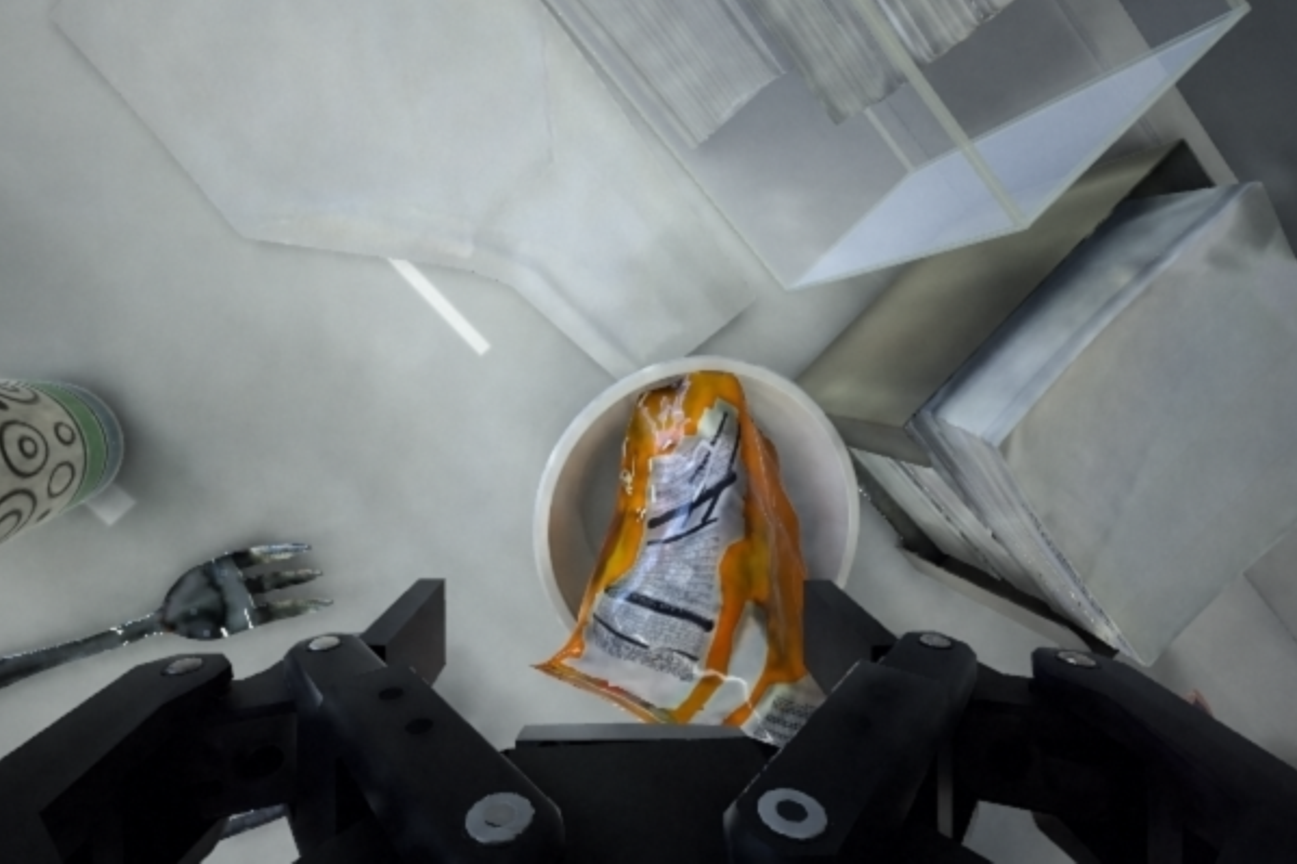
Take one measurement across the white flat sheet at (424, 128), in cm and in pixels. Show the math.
Real size ~ 17.2 cm
Edge pixels: (292, 244), (553, 17)
Size in pixels = sqrt((553 - 292)**2 + (244 - 17)**2) = 346 px
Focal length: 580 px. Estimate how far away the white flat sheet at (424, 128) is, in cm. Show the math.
Depth = focal length * real size / size in pixels = 580 * 17.2 / 346 = 28.8 cm
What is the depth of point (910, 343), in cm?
25.8
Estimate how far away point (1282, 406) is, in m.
0.21
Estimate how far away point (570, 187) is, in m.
0.30
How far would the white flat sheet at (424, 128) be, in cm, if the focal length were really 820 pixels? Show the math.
Depth = focal length * real size / size in pixels = 820 * 17.2 / 346 = 40.8 cm
